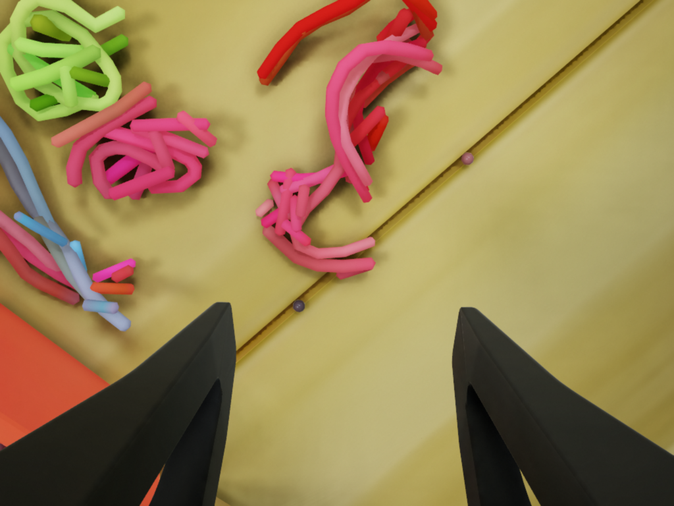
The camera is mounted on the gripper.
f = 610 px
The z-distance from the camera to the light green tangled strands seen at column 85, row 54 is 204mm.
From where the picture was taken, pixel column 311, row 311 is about 283mm away.
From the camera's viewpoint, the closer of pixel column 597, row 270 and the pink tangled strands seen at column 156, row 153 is the pink tangled strands seen at column 156, row 153.
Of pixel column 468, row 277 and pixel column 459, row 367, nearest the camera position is pixel column 459, row 367.
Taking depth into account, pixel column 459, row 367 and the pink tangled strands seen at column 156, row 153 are 151mm apart.
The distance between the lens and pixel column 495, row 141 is 275mm.
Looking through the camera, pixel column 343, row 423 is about 312mm away.
